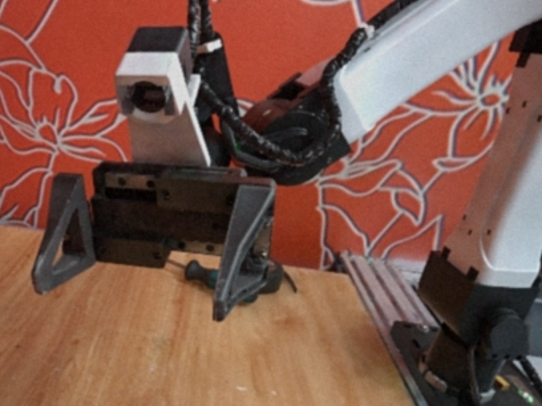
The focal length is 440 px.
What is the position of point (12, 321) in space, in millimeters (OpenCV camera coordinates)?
(-311, 143, 451)

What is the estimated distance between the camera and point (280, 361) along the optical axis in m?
0.516

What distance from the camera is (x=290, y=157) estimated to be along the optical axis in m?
0.318

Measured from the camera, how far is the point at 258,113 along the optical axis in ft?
1.231

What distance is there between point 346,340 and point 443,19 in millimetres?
379

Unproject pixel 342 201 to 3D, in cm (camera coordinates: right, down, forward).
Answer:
(9.7, 0.1, 80.3)

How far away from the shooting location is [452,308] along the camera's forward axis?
1.582 feet

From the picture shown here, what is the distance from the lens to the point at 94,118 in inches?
27.51

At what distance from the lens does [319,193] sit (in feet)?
2.603

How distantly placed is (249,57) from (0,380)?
0.562 metres

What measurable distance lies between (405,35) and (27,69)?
58.4 cm

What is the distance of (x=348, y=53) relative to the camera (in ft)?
1.135

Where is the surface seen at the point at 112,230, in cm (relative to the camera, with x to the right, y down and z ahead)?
(-11.3, 1.9, 28.4)

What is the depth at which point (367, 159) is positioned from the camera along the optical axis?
0.782m

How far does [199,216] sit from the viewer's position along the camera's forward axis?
27.7cm
